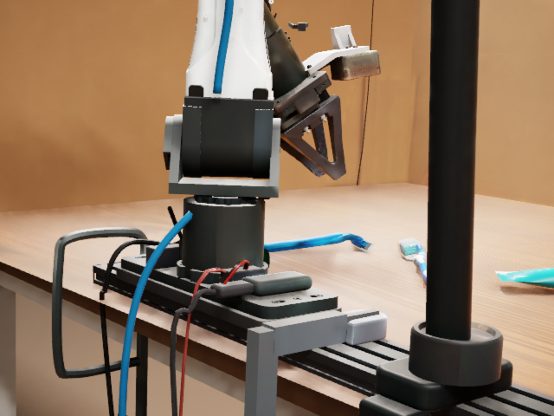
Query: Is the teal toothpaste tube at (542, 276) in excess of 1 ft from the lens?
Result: yep
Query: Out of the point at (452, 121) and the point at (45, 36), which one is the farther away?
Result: the point at (45, 36)
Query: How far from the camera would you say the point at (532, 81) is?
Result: 4.8 ft
